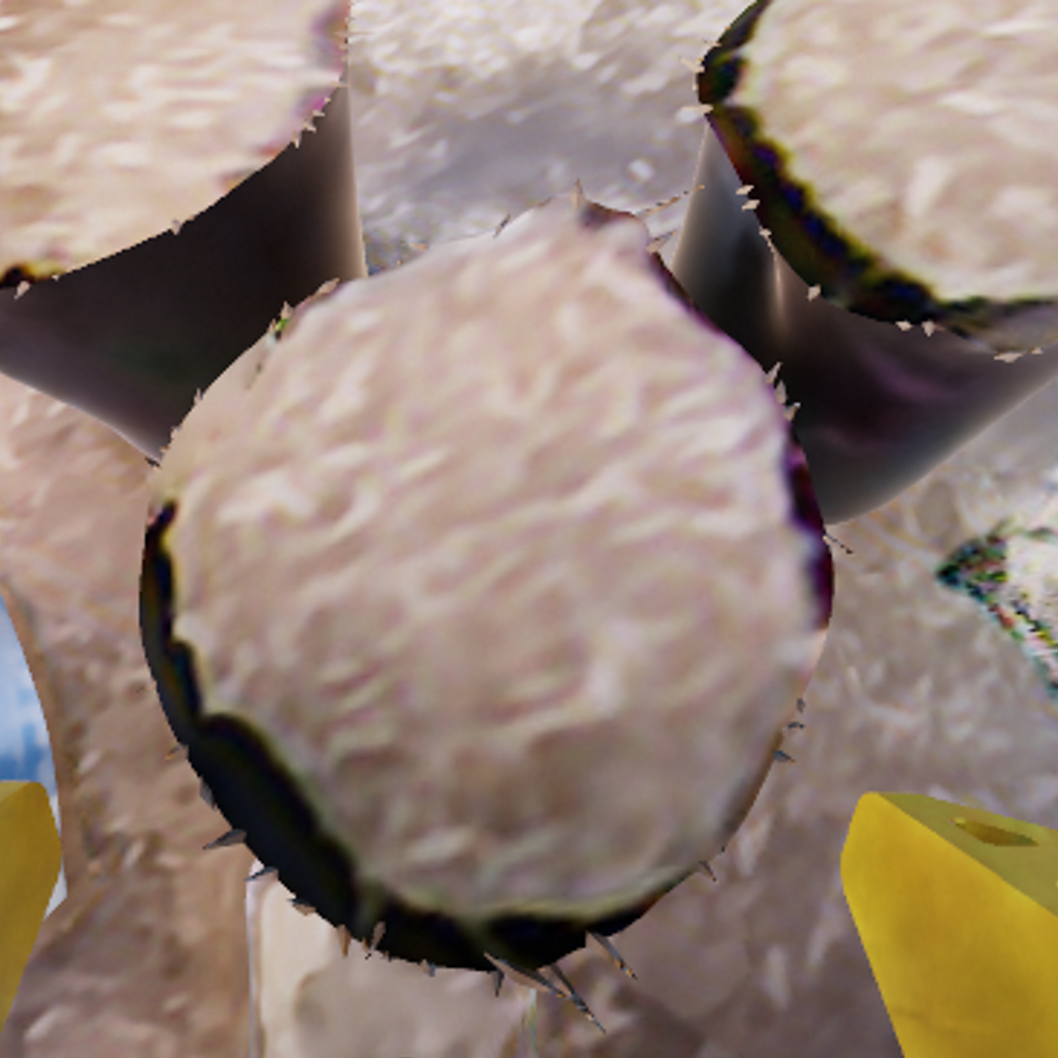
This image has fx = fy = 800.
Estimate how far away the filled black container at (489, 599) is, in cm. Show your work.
True span ≈ 10.0 cm
Edges: (349, 281), (631, 923)
Apparent span = √((631 - 349)² + (923 - 281)²) = 701 px
Distance from the camera = focal length · true span / apparent span = 800 · 10.0 / 701 = 11.4 cm
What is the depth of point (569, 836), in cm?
9.4
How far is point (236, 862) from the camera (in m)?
0.199
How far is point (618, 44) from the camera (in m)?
0.289
